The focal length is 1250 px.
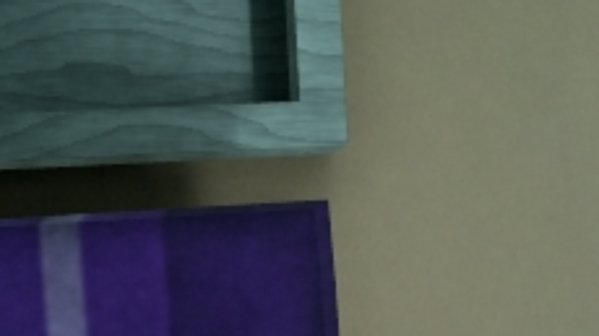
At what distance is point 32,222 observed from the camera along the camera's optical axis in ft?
0.606

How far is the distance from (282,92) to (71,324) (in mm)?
87

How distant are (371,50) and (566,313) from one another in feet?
0.226

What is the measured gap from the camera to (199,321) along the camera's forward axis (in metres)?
0.170

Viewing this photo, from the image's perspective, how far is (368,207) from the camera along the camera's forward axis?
0.259 metres

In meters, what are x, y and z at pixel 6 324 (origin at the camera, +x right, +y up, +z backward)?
(-0.042, -0.023, -0.185)

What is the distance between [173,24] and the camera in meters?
0.253

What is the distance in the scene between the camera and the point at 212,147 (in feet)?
0.714

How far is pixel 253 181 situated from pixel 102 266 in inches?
3.24

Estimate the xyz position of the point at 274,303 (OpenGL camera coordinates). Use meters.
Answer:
(-0.003, -0.018, -0.165)

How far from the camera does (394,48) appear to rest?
0.260 m

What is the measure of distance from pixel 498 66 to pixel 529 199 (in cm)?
2.9

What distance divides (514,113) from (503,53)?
0.013 m

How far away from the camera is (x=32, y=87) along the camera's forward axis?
251mm

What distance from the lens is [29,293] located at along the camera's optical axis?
0.184 m

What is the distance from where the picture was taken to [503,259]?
26.0cm

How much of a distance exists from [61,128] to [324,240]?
70 millimetres

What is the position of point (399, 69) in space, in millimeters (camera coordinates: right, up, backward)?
(21, 21, -260)
